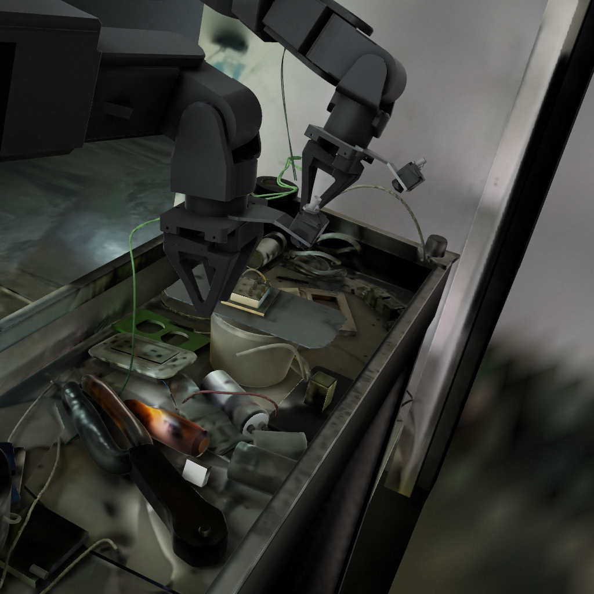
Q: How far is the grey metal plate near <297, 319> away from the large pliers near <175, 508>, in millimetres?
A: 294
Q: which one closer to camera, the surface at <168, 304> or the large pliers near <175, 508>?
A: large pliers near <175, 508>
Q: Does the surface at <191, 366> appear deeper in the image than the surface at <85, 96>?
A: yep
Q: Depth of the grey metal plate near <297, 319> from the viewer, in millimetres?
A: 888
